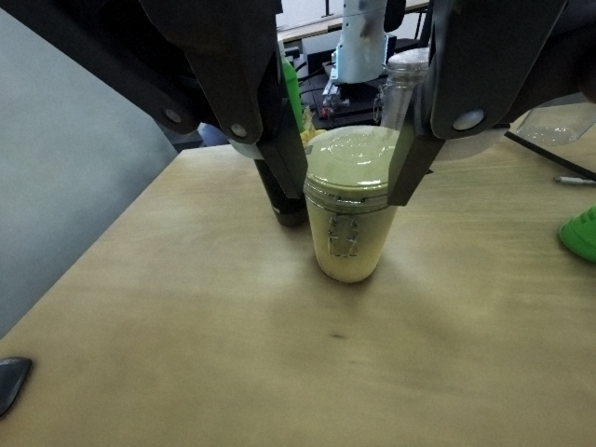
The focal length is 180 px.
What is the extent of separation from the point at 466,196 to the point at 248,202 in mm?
396

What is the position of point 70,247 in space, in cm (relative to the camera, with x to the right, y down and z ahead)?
(-48.2, 5.0, 37.9)

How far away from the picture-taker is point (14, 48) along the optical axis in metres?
0.312

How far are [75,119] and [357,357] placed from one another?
2.242 ft

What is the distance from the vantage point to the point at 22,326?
0.942ft

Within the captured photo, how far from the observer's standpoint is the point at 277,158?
0.063 metres

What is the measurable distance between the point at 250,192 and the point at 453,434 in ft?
1.408

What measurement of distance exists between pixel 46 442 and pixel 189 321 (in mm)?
166

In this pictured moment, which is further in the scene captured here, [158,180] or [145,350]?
[158,180]

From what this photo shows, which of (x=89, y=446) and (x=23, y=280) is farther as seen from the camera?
(x=23, y=280)

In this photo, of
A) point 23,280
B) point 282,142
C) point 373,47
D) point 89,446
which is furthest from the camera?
point 373,47

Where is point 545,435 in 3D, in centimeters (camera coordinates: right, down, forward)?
(19.7, 16.9, 14.3)

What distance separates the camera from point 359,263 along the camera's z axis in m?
0.198

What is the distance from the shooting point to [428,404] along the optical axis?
16.3 centimetres

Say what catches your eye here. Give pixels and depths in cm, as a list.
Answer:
- black power cable (529, 145): 32.4 cm

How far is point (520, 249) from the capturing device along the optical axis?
0.233 m

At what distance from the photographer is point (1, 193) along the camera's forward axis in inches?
11.85

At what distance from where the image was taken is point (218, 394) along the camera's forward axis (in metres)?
0.193
